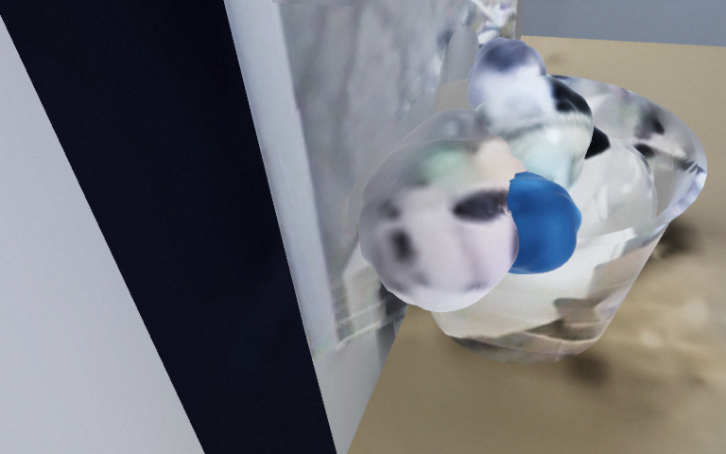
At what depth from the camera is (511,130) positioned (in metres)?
0.830

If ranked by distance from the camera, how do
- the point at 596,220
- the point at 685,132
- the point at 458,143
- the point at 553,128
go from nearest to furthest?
1. the point at 458,143
2. the point at 553,128
3. the point at 596,220
4. the point at 685,132

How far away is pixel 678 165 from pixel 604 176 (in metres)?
0.152

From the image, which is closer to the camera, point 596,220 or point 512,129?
point 512,129

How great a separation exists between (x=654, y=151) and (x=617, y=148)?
140 millimetres

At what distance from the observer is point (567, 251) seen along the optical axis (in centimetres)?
71.9

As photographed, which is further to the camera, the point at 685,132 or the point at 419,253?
the point at 685,132

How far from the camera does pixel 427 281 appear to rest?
0.654m

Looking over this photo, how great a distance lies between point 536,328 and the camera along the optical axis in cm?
105.3

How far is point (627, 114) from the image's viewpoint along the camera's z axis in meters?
1.172

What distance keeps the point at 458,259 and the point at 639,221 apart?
490 millimetres

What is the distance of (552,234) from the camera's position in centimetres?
70.6

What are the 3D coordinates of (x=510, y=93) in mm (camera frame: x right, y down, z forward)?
(209, -189, 865)

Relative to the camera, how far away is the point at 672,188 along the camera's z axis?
1025 mm

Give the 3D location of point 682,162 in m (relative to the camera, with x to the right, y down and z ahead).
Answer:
(0.536, -0.109, 1.026)

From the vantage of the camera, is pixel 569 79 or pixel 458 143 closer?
pixel 458 143

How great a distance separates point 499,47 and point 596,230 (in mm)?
320

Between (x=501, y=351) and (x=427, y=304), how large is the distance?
536mm

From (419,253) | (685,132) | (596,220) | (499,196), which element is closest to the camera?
(419,253)

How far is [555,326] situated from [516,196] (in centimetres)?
41.0

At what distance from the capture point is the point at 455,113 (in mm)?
882

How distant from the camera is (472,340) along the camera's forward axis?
3.784 ft

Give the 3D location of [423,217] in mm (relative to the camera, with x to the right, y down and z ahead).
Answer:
(69, -11, 699)
